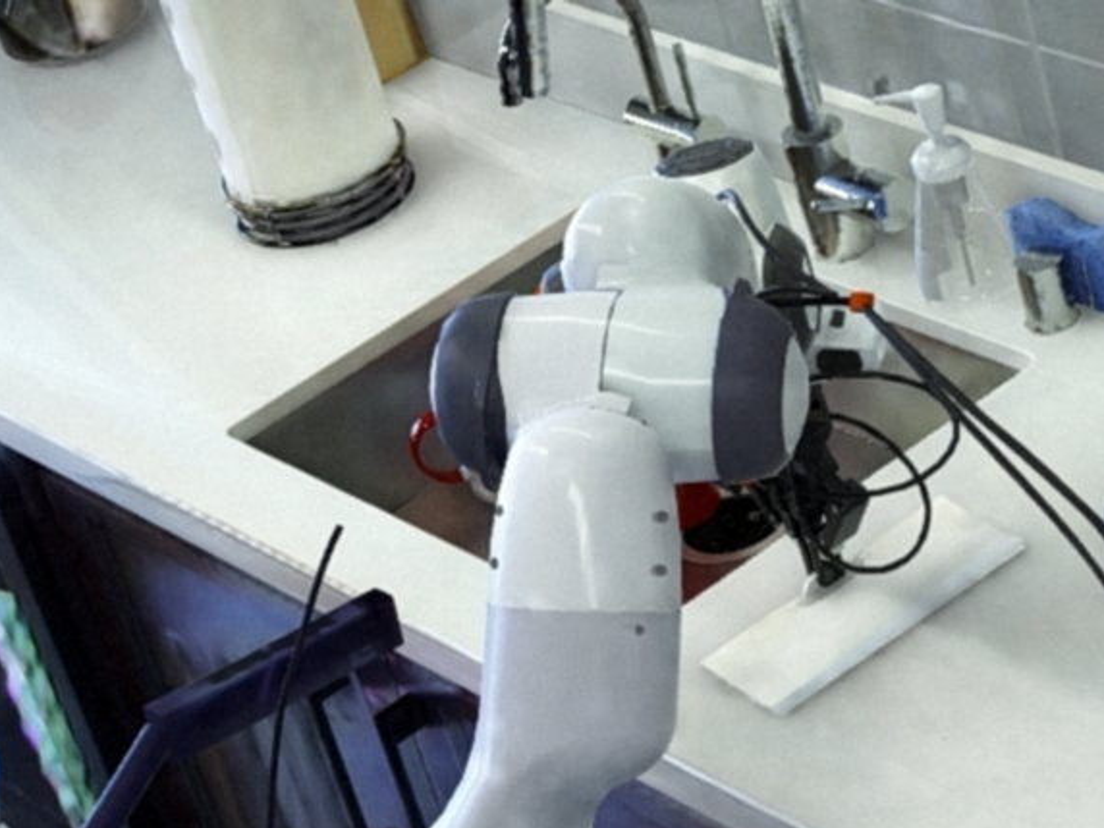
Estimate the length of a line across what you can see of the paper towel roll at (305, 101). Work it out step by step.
Actual size ≈ 15.7 cm
Edges: (208, 133), (379, 77)
Size in pixels = √((379 - 208)² + (133 - 77)²) = 180 px
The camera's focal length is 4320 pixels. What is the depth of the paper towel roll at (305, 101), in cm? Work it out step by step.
Depth = focal length × actual size / size in pixels = 4320 × 15.7 / 180 = 376.8 cm
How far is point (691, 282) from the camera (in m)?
2.52
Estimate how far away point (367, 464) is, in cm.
366.0
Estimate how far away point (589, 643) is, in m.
2.38
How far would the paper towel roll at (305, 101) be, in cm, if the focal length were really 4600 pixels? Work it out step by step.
Depth = focal length × actual size / size in pixels = 4600 × 15.7 / 180 = 401.2 cm
